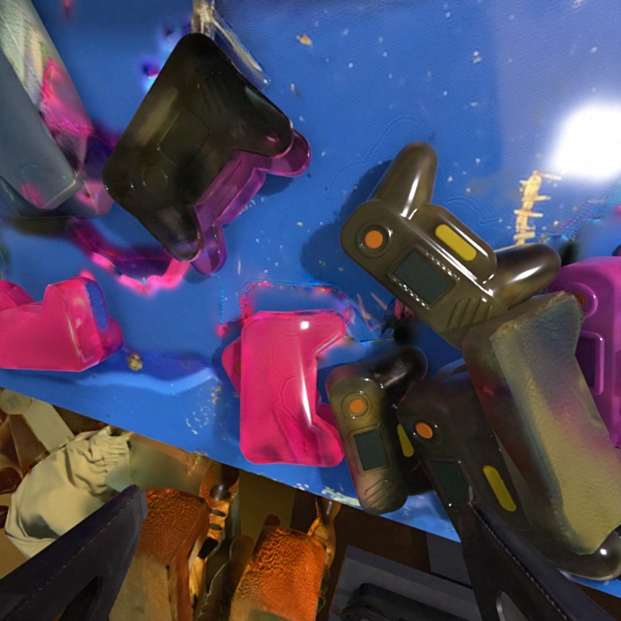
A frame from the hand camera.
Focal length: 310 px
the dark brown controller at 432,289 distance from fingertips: 13.1 cm
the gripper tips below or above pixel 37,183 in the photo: below
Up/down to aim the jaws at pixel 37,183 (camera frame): up
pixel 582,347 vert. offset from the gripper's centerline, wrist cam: up: 0.6 cm
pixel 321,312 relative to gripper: right: 0.6 cm; up: 0.8 cm; forward: 14.1 cm
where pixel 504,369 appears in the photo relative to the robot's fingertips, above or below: above
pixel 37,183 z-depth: 22.9 cm
